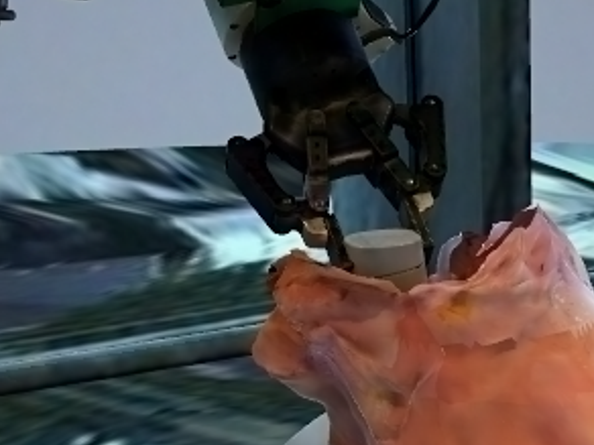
Q: The spot at pixel (407,9) and the spot at pixel (338,399): which of them is farther from the lens?
a. the spot at pixel (407,9)
b. the spot at pixel (338,399)
A: a. the spot at pixel (407,9)
Q: The spot at pixel (426,118) and the spot at pixel (517,173): which of them is farther from the lens?
a. the spot at pixel (517,173)
b. the spot at pixel (426,118)
A: a. the spot at pixel (517,173)
Q: I want to know how far the spot at pixel (316,385) is from the camera.
a. 100 centimetres
b. 203 centimetres
c. 50 centimetres
A: a. 100 centimetres
Q: Let me know the depth of the spot at pixel (440,399).
a. 93 centimetres
b. 42 centimetres
A: a. 93 centimetres
